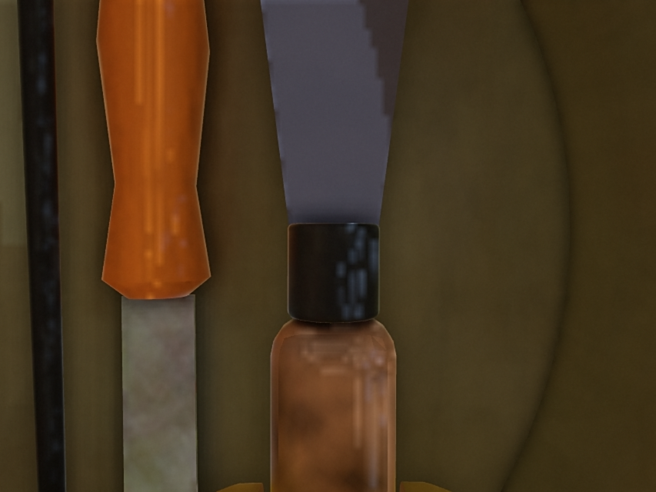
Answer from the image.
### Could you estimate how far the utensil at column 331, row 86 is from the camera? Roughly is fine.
8 cm

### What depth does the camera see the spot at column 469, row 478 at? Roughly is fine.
12 cm

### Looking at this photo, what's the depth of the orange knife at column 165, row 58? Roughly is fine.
10 cm

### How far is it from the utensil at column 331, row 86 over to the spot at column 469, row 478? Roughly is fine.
9 cm

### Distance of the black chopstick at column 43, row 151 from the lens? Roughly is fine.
10 cm

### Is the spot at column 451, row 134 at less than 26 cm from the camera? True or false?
True

